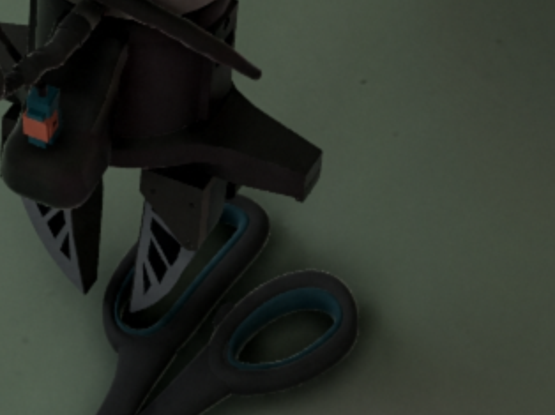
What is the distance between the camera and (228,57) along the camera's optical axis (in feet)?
5.27

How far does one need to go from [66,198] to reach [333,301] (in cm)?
16.6

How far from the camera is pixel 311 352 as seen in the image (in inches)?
67.29

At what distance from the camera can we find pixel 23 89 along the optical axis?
164.9 centimetres

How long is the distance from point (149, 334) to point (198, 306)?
0.02 m

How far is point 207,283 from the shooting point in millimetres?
1728

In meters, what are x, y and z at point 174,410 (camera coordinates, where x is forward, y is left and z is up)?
(1.695, 0.038, -0.076)

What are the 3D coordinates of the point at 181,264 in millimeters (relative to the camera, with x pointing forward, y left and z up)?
(1683, 36, -21)

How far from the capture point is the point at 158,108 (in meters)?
1.62

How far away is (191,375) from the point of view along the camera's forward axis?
1704 millimetres

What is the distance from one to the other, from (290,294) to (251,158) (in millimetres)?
104

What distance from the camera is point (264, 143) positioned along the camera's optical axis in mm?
1640

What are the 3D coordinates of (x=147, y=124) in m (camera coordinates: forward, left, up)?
(1.623, 0.046, 0.030)

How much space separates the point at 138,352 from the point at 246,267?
6.0 centimetres

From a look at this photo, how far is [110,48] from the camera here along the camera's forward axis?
158.9 centimetres

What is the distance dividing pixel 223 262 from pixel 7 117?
11.7 cm

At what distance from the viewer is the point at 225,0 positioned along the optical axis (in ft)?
5.28
